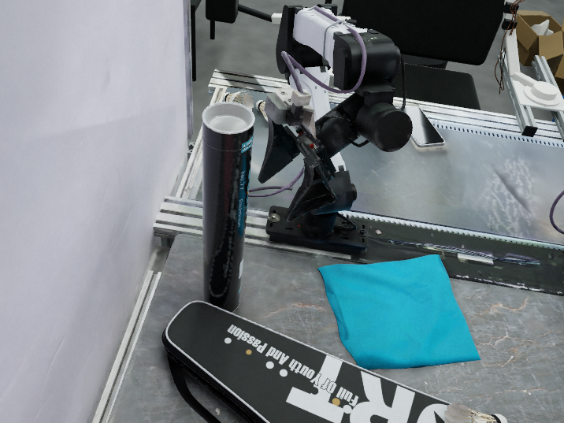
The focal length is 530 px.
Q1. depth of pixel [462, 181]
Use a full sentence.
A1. From where the picture was taken, pixel [462, 181] is about 121.9 centimeters away.

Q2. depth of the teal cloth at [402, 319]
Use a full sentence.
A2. From where the picture was taken, the teal cloth at [402, 319] is about 92.8 centimeters away.

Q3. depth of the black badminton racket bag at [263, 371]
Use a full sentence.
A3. From where the picture was taken, the black badminton racket bag at [263, 371] is about 79.7 centimeters away.

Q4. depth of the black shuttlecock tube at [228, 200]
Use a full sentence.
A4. From where the picture was taken, the black shuttlecock tube at [228, 200] is about 71.1 centimeters away.

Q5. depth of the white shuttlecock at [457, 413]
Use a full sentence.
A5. From where the picture was taken, the white shuttlecock at [457, 413] is about 76.0 centimeters away.

